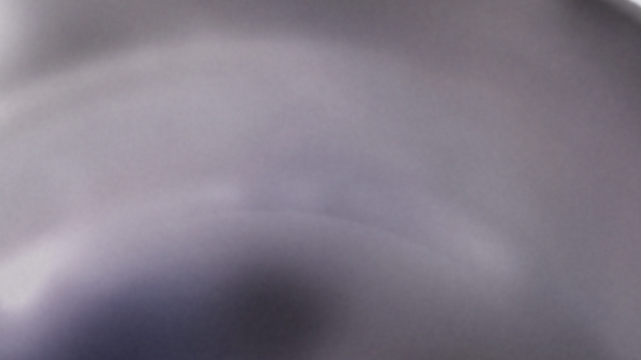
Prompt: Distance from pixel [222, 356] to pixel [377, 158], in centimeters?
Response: Close to 3.7 cm.

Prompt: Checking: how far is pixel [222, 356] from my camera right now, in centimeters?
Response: It's 14.4 cm away.

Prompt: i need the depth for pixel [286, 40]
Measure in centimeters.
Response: Pixel [286, 40] sits about 12.9 cm away.

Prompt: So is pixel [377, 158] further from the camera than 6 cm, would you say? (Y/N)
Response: Y

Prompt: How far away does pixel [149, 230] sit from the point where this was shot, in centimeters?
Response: It's roughly 15.4 cm from the lens.

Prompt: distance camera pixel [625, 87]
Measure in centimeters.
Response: Close to 10.7 cm.

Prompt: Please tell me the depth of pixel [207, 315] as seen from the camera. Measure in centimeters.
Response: Roughly 14.8 cm from the viewpoint.

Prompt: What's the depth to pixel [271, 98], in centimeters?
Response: Estimated at 13.9 cm.

